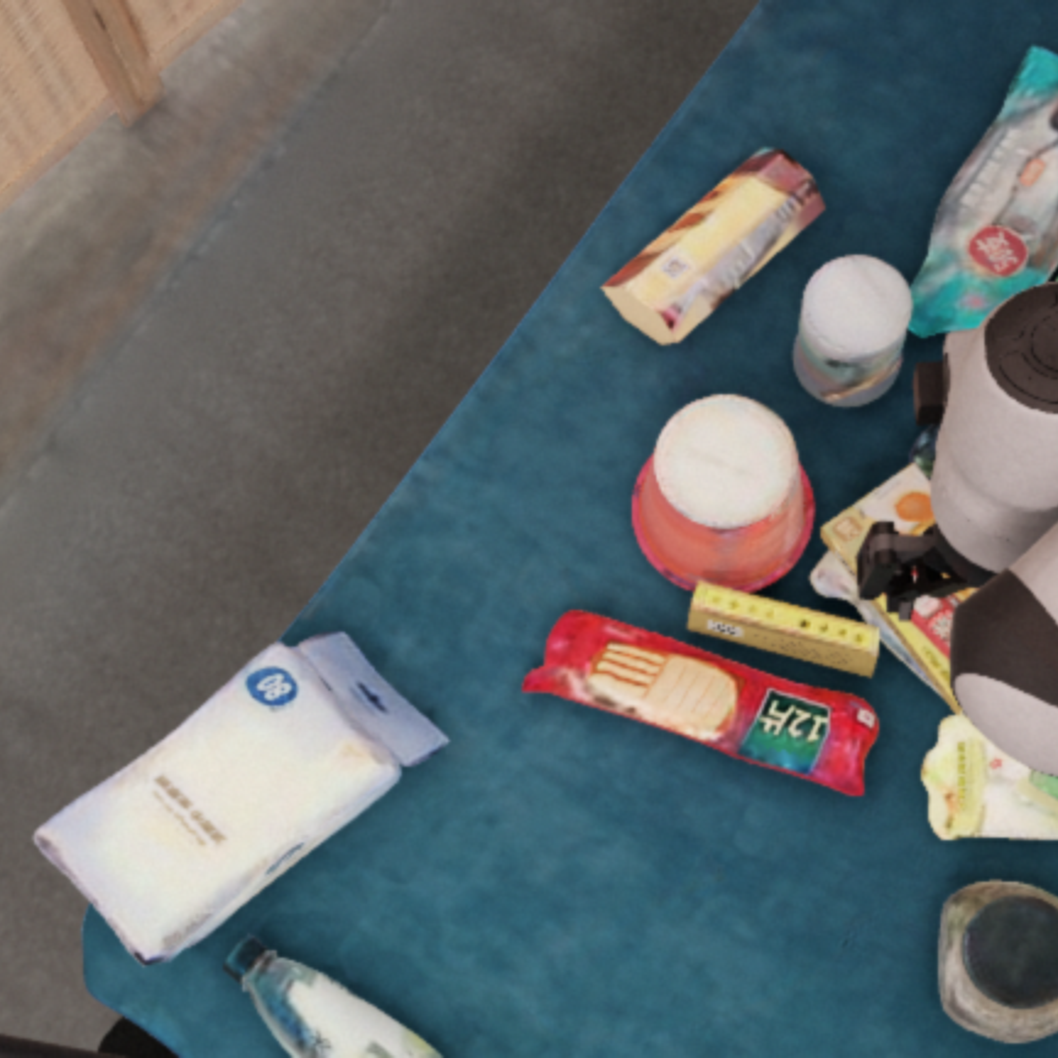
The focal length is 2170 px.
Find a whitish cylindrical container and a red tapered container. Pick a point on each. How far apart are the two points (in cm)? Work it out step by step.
Whitish cylindrical container: pixel (860, 385), depth ≈ 144.8 cm
Red tapered container: pixel (753, 517), depth ≈ 136.6 cm
Gap in the image plane ≈ 12.7 cm
Depth gap = 144.8 − 136.6 = 8.2 cm
Straight-line distance = √(gap in the image plane² + depth gap²) = √(12.7² + 8.2²) = 15.1 cm
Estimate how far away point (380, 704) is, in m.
1.448
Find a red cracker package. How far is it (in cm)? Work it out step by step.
Position in the image: (667, 684)
Edges: (546, 648), (869, 750)
Size in the image = √((869 − 546)² + (750 − 648)²) = 339 px
Physical size ≈ 21.7 cm
Distance = focal length × physical size ÷ size in the image = 2170 × 21.7 ÷ 339 = 138.9 cm
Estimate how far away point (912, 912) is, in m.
1.386
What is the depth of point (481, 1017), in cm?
141.7
